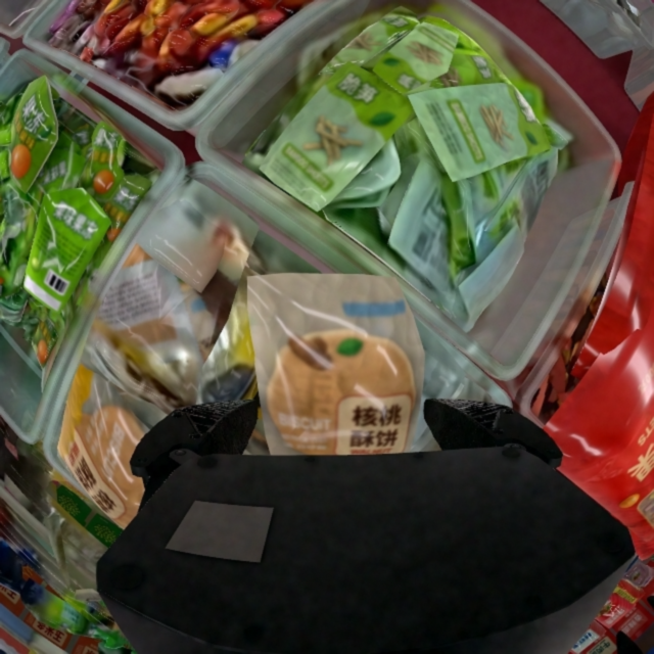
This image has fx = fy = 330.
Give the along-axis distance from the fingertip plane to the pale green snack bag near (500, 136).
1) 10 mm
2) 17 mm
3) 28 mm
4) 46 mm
4)
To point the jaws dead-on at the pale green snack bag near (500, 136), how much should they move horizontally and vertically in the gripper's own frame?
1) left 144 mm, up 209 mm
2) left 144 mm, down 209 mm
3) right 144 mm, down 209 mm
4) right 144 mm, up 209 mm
4)
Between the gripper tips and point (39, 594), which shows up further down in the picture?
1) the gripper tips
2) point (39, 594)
2)
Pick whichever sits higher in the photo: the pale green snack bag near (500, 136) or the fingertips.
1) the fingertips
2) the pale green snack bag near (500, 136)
2)
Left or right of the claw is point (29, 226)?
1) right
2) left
2)
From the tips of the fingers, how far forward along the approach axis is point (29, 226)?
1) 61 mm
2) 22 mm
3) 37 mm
2)
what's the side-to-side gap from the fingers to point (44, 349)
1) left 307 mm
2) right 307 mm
1)
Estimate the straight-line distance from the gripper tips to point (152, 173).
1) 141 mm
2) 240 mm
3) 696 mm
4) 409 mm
2)
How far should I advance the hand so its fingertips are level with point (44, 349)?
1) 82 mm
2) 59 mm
2)
